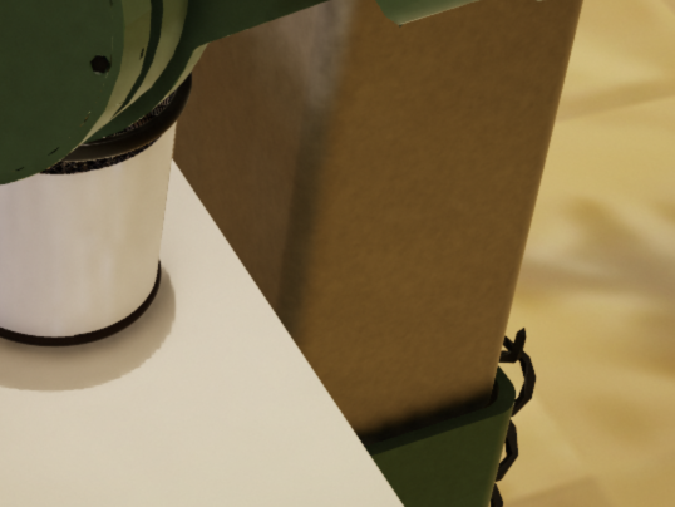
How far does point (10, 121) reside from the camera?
46.4cm

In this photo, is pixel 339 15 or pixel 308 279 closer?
pixel 339 15

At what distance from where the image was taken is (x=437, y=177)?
969 millimetres

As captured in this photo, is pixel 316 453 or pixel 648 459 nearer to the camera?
pixel 316 453

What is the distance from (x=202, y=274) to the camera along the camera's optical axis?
2.880ft

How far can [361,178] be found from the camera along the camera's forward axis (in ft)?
3.101

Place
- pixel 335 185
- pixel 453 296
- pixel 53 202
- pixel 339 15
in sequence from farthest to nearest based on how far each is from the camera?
pixel 453 296 > pixel 335 185 > pixel 339 15 > pixel 53 202

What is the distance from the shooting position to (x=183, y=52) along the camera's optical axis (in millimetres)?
510

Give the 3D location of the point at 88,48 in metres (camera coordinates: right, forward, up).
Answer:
(-0.049, 0.457, 0.041)

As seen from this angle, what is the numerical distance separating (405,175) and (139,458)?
21.0cm

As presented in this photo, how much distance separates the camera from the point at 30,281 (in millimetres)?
816

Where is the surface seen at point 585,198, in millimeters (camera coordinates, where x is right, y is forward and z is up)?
(278, 2571, 61)

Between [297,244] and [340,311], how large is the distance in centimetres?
4.8

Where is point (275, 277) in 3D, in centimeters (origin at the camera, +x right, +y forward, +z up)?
(-2.7, 98.5, -1.0)

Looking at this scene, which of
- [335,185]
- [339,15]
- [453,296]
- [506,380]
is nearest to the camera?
[339,15]

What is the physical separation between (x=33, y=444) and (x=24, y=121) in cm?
35.4

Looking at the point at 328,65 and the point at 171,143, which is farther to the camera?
the point at 328,65

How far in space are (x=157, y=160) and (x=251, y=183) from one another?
0.594 feet

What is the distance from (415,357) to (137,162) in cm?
28.3

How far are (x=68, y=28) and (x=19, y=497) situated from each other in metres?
0.356

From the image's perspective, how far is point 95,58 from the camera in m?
0.457

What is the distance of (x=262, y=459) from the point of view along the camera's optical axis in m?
0.810

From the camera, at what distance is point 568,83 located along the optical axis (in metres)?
2.726
